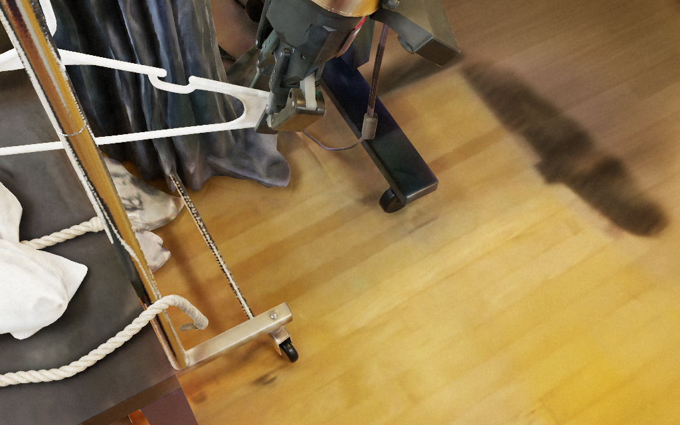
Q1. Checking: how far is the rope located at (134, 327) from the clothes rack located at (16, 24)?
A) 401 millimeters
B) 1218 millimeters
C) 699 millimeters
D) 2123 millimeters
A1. A

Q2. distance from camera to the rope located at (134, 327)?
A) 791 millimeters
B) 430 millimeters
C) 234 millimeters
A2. A

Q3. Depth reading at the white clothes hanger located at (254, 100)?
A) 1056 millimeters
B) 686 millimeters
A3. B

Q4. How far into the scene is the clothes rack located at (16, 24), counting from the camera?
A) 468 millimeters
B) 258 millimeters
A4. A

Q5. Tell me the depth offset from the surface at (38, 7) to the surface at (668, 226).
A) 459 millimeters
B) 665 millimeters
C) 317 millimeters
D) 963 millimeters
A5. D

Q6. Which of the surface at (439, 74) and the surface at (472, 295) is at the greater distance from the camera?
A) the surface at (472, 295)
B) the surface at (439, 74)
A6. B

